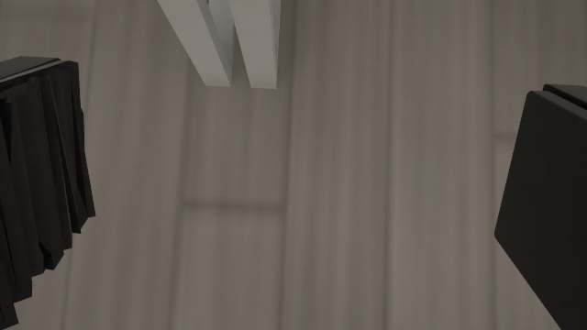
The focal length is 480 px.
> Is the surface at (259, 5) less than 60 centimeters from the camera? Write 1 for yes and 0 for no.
1
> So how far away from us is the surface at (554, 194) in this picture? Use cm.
7 centimeters
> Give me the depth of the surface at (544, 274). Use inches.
3 inches
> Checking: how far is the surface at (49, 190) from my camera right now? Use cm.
7 centimeters
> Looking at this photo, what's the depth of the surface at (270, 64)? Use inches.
26 inches
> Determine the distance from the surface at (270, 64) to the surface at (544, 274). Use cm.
61 centimeters
